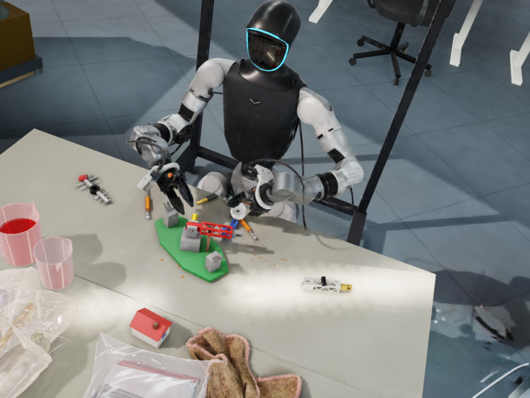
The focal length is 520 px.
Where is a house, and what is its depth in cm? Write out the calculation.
Location: (152, 326)
Opposite edges: (132, 318), (166, 336)
Apparent size = sqrt((166 - 132)^2 + (336 - 318)^2) = 38 px
Physical size: about 8.2 cm
Depth = focal length * physical size / apparent size = 520 * 8.2 / 38 = 112.2 cm
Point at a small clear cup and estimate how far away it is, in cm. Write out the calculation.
Location: (56, 261)
Opposite edges: (50, 236), (52, 289)
Apparent size = sqrt((52 - 50)^2 + (289 - 236)^2) = 53 px
Physical size: about 11.5 cm
Depth = focal length * physical size / apparent size = 520 * 11.5 / 53 = 112.8 cm
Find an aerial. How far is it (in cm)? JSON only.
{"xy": [105, 199], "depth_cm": 133.0}
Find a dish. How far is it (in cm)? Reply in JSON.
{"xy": [241, 213], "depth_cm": 136.0}
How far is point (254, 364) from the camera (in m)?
1.071
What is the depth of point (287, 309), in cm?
118.5
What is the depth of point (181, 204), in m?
1.267
